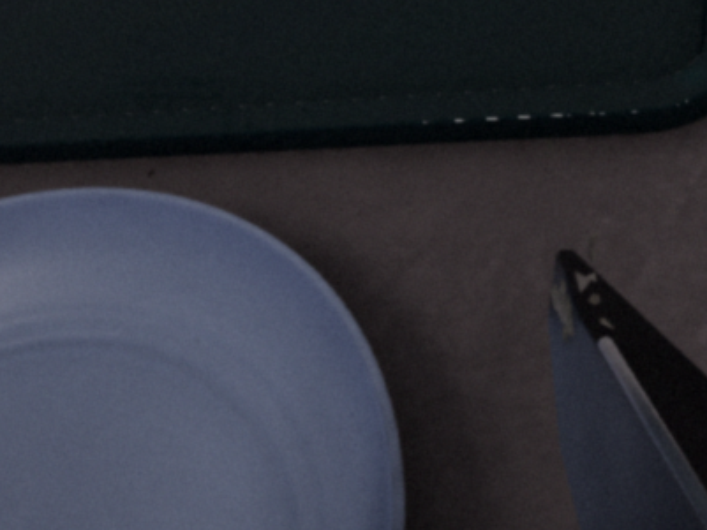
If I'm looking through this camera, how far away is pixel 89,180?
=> 359 millimeters
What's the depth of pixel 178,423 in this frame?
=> 290 millimeters
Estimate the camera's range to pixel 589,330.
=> 128 millimeters
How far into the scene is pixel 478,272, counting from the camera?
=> 299 millimeters
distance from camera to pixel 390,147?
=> 333 millimeters
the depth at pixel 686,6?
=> 329 millimeters
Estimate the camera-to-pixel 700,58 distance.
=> 309 millimeters
